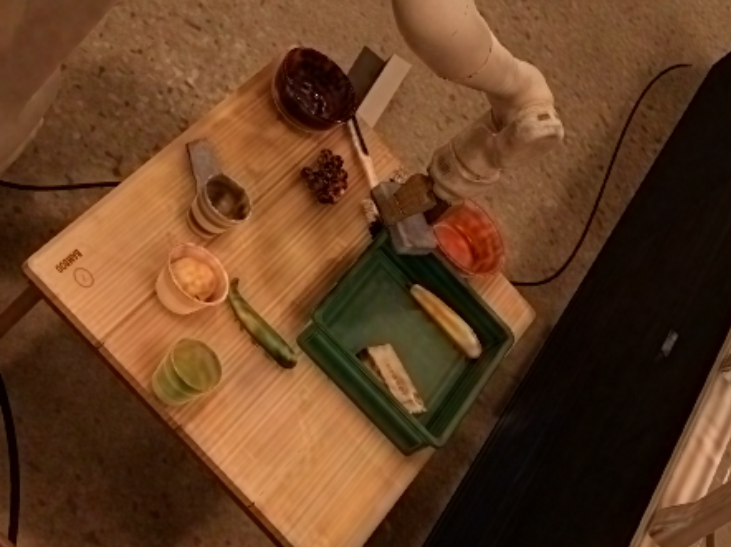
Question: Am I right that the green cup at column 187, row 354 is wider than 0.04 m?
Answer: Yep

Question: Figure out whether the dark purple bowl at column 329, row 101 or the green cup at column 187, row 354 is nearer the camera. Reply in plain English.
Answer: The green cup at column 187, row 354 and the dark purple bowl at column 329, row 101 differ in depth, and the closer of them is the green cup.

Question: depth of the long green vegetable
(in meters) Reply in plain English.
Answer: The estimated depth of the long green vegetable from the camera is 2.7 m.

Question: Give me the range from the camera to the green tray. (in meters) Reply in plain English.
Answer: Along the camera's viewing axis, the green tray is 2.9 m out.

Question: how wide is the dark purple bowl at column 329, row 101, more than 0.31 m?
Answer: Nope

